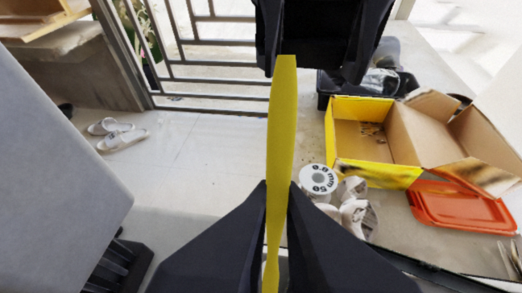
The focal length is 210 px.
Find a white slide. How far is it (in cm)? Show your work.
Location: (108, 128)
Edges: (87, 129), (128, 123)
Size in pixels = sqrt((128 - 87)^2 + (129 - 123)^2) = 41 px
Real size ≈ 24.7 cm
Depth = focal length * real size / size in pixels = 210 * 24.7 / 41 = 126.5 cm
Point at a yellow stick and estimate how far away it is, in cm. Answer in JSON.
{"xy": [287, 68], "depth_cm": 7.8}
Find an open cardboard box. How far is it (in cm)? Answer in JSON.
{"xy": [465, 150], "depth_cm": 37.0}
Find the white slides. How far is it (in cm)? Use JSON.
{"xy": [126, 139], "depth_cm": 122.6}
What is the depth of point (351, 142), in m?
0.403
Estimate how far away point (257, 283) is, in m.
0.089
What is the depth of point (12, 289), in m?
0.201
